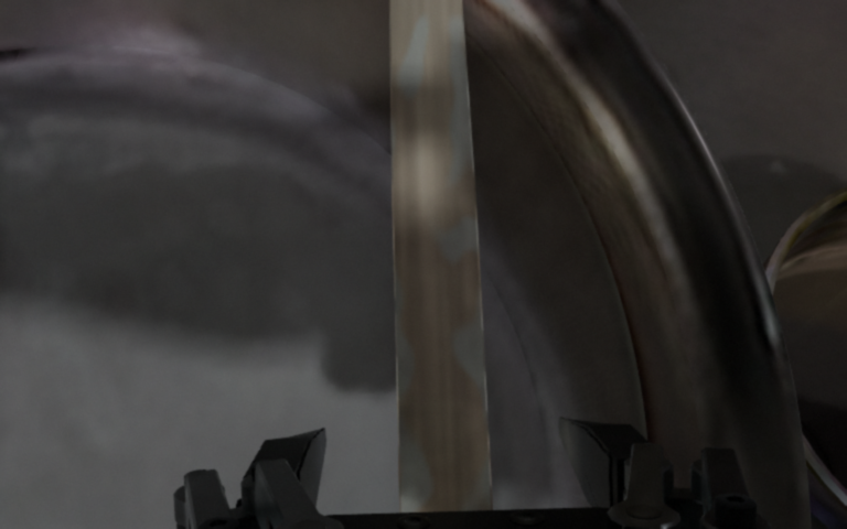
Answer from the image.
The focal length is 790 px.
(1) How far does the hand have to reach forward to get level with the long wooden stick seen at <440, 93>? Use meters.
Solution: 0.023 m.
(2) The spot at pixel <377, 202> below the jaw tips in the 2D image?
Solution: No.
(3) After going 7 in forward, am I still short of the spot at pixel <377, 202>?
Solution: No.
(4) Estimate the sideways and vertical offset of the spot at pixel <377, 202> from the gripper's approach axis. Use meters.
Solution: 0.023 m left, 0.067 m up.
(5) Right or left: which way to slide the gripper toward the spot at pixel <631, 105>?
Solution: Right.
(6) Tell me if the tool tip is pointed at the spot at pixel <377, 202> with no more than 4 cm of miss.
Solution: No.
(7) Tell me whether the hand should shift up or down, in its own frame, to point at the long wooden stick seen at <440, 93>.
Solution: Up.
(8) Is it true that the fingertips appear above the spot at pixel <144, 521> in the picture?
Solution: Yes.
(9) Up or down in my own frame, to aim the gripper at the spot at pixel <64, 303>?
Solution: Up.
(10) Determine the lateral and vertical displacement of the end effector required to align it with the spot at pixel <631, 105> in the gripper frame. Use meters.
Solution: 0.061 m right, 0.098 m up.
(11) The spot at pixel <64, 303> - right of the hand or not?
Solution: No.
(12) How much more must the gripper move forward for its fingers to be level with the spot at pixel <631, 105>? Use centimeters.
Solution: 2.3 cm.
